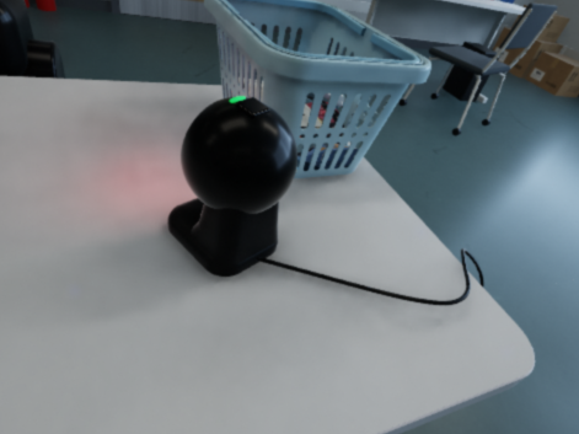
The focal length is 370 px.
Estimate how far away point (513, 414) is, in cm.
111.9
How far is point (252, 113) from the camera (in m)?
0.27
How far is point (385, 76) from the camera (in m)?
0.39
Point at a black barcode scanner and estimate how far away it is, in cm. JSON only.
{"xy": [236, 140], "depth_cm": 26.6}
